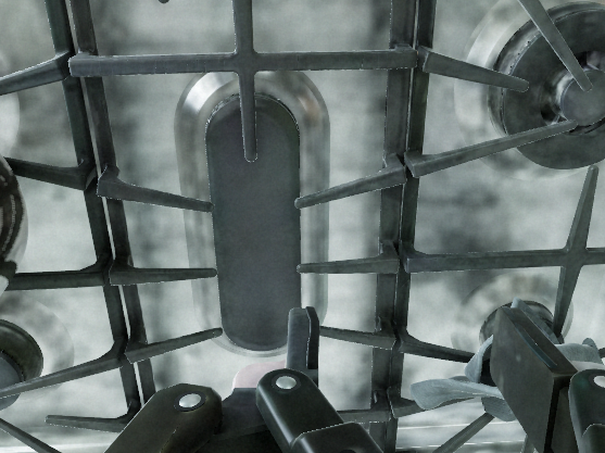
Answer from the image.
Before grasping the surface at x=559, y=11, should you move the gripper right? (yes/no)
yes
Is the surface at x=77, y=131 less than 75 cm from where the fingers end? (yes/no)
yes
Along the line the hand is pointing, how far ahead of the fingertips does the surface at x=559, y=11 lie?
27.6 cm
